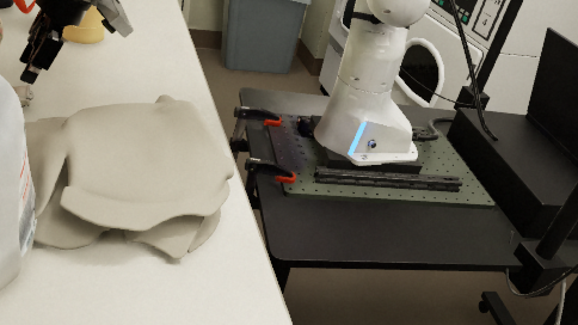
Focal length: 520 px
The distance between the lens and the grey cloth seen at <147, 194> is 72.9 cm.
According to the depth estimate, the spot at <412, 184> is 106.9 cm from the camera.
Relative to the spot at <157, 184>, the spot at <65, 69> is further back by 33.8 cm.
